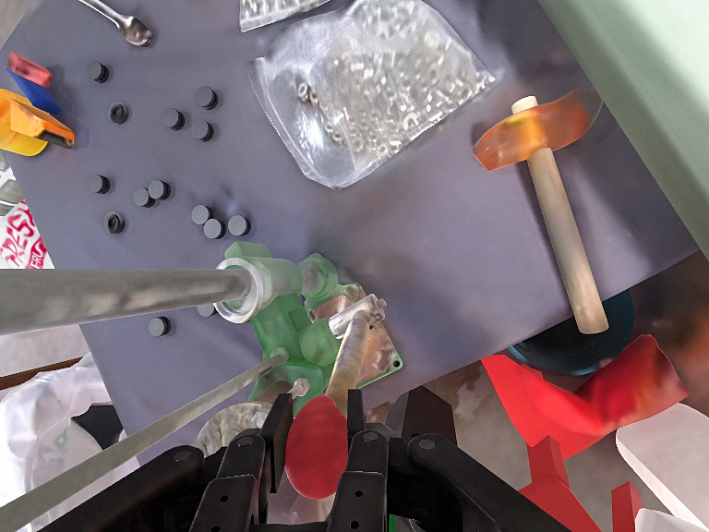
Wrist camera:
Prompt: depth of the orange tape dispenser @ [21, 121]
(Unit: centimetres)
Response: Roughly 58.0 cm

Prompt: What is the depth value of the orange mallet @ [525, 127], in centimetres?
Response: Roughly 39.0 cm

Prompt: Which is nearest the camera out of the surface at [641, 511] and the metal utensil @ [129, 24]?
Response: The surface at [641, 511]

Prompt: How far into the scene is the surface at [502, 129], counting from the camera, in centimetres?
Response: Roughly 40.0 cm

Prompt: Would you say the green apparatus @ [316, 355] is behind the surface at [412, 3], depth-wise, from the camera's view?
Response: Nope

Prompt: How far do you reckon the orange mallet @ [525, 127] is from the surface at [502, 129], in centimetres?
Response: Roughly 2.5 cm

